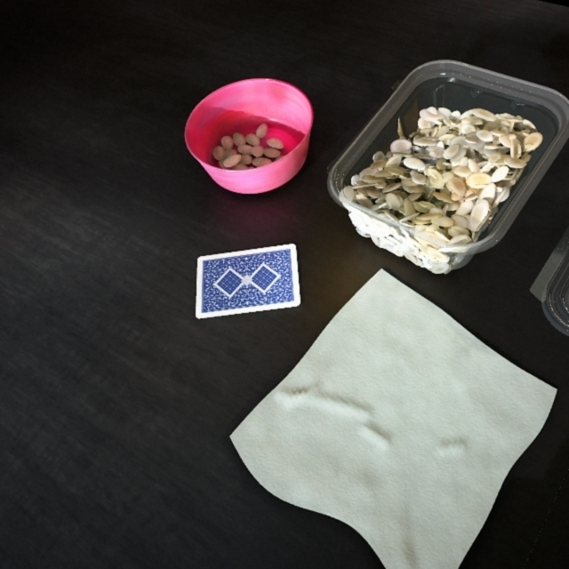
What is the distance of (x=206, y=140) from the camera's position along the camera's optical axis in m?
0.583

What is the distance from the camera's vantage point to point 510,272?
0.472 metres

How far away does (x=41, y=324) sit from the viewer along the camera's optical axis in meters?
0.517

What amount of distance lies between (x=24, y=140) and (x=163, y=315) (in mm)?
301

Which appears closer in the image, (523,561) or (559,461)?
(523,561)

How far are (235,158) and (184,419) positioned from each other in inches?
10.11

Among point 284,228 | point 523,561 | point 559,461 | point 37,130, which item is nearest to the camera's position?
point 523,561

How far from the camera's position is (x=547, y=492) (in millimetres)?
383

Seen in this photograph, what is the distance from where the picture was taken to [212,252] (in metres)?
0.529

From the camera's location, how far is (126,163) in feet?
1.995

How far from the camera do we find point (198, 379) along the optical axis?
18.31 inches

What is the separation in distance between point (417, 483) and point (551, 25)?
1.632 feet

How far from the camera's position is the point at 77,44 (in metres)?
0.735

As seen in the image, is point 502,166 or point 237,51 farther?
point 237,51

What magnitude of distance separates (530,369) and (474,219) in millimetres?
117

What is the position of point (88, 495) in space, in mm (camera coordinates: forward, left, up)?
(429, 142, -153)

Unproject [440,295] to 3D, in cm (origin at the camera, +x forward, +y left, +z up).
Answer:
(47.1, -12.4, -0.9)
